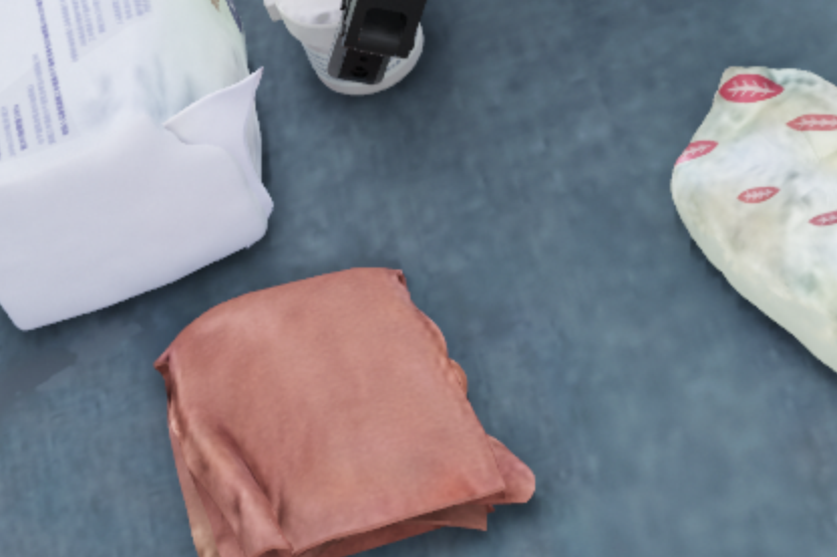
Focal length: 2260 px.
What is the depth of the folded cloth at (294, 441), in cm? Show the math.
Real size ≈ 11.2 cm
Opposite edges: (182, 490), (462, 369)
Apparent size = √((462 − 182)² + (490 − 369)²) = 305 px
Distance = focal length × real size / apparent size = 2260 × 11.2 / 305 = 83.0 cm
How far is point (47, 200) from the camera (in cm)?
82.6
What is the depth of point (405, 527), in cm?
79.3
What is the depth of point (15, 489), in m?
0.859
